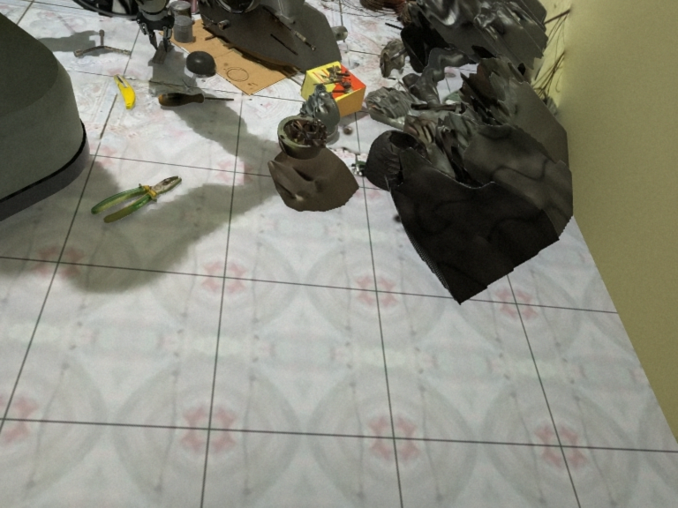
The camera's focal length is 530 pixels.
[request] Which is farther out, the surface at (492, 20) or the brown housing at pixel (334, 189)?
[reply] surface at (492, 20)
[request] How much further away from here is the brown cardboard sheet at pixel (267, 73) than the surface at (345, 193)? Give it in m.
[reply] 0.27
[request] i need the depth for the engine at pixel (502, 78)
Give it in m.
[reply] 1.35
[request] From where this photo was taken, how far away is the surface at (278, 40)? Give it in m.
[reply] 1.44
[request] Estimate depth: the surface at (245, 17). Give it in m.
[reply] 1.44
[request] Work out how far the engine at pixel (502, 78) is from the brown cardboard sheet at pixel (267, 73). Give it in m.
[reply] 0.64
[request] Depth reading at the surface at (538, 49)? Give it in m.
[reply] 1.51
